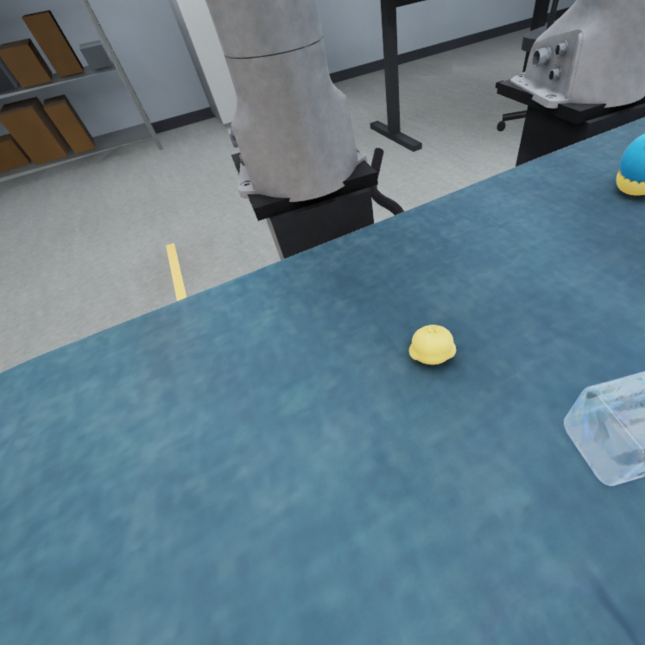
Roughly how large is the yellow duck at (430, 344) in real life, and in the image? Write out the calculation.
Real size ≈ 3.3 cm
Edges: (411, 344), (454, 344)
Size in pixels = 454 - 411 = 43 px
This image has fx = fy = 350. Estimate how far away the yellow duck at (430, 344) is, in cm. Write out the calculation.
Depth = focal length × real size / size in pixels = 350 × 3.3 / 43 = 26.9 cm
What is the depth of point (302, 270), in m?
0.373
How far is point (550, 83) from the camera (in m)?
0.571
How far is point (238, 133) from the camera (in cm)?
41.6
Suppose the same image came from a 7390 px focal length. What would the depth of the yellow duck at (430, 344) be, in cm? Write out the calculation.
Depth = focal length × real size / size in pixels = 7390 × 3.3 / 43 = 567.1 cm
